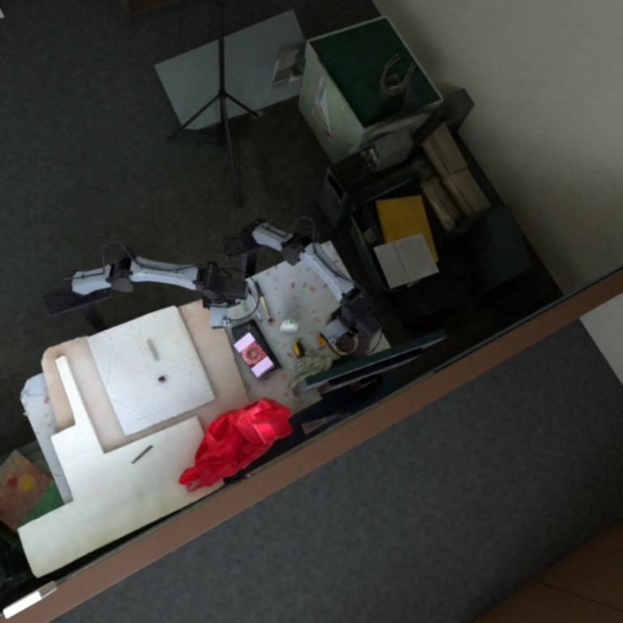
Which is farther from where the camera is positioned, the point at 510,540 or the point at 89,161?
the point at 89,161

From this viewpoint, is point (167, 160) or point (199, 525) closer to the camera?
point (199, 525)

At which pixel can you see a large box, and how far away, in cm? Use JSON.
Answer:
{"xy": [347, 61], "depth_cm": 256.4}

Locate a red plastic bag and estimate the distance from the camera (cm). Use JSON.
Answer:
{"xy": [240, 430], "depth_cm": 171.9}

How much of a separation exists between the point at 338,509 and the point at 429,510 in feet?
1.346

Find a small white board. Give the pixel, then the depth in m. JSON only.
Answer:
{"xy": [132, 352], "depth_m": 1.792}

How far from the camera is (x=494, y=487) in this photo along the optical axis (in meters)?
2.543

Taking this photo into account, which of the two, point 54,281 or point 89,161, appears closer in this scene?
point 54,281

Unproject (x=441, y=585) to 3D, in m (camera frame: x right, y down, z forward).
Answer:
(0.560, 1.177, 2.392)

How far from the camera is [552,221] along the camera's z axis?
272.1 centimetres

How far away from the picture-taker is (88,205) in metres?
2.647

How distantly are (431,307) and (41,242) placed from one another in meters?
1.813

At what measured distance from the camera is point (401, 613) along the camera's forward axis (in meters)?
2.338

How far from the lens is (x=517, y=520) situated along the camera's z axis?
8.251ft

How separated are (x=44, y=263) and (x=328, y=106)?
1.509 metres

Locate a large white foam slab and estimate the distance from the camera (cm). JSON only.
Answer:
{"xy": [120, 504], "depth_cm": 166.3}

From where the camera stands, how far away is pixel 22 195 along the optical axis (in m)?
2.615

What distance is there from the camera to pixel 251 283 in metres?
1.964

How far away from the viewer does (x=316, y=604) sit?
230.2 cm

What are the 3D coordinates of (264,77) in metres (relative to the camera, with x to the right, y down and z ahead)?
(-0.250, -1.255, 2.984)

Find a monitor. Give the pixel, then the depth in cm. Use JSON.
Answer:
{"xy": [331, 384], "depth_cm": 159.5}

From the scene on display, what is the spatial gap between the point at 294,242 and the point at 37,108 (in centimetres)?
187.2
